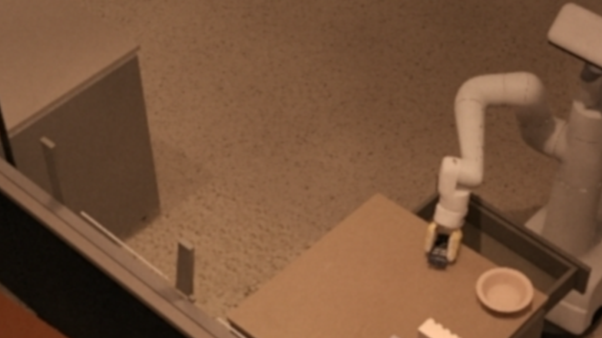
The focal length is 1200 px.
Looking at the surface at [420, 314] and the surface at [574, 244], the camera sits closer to the surface at [420, 314].
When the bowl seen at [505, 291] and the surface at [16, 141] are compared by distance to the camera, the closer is the bowl seen at [505, 291].
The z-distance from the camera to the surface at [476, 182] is 3.42 m.
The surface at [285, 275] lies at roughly 3.55 m from the camera.
